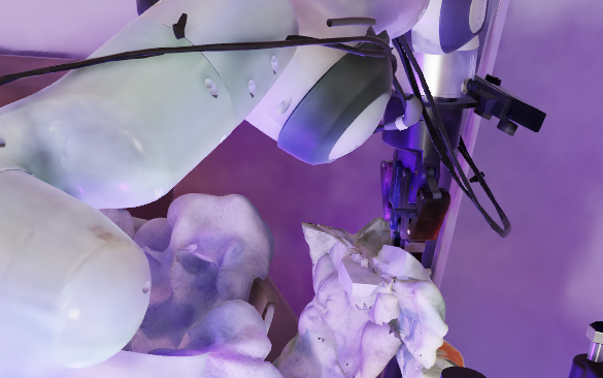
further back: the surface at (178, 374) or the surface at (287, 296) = surface at (287, 296)
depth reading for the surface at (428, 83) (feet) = 8.1
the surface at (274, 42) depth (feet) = 6.2
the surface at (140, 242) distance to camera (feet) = 9.0
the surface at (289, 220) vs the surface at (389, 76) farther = surface at (289, 220)
